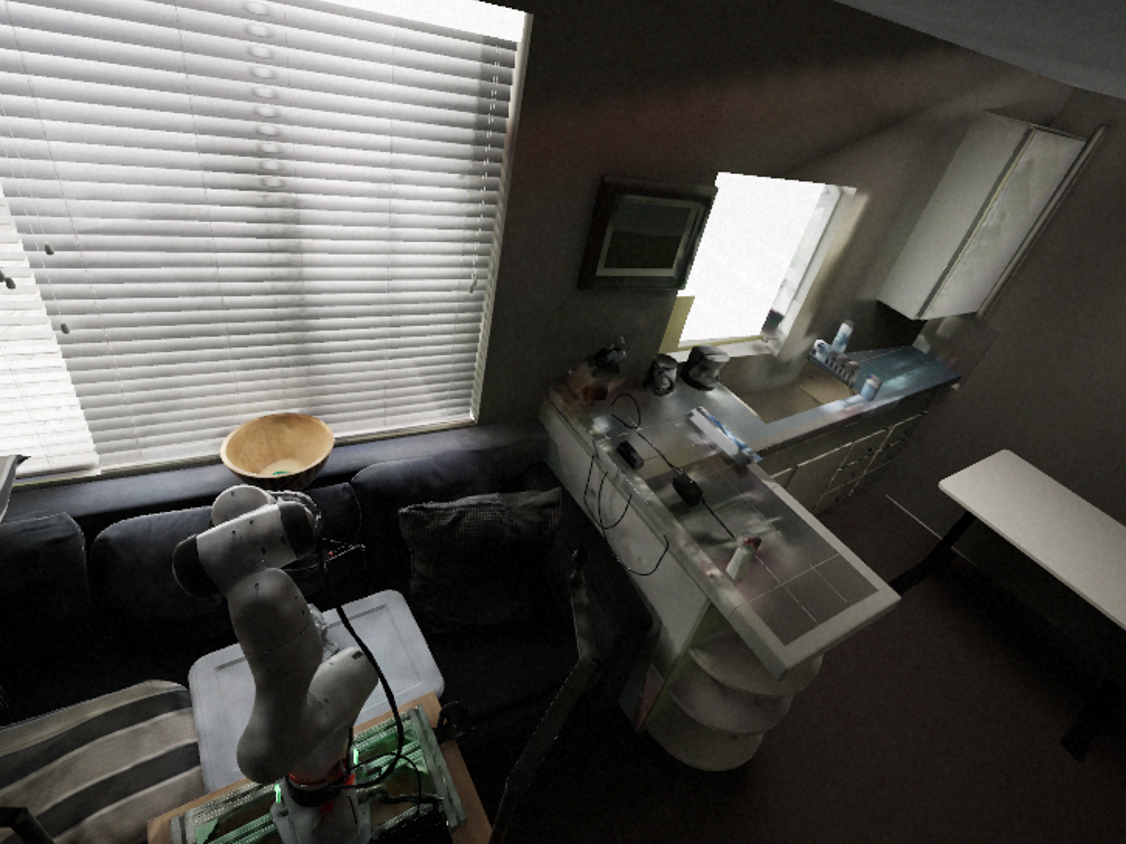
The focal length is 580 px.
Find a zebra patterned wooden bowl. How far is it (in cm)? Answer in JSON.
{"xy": [265, 447], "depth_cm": 189.7}
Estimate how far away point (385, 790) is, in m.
1.228
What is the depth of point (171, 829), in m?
1.144
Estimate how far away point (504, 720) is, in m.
1.846
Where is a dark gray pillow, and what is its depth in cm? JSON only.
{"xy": [467, 540], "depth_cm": 191.3}
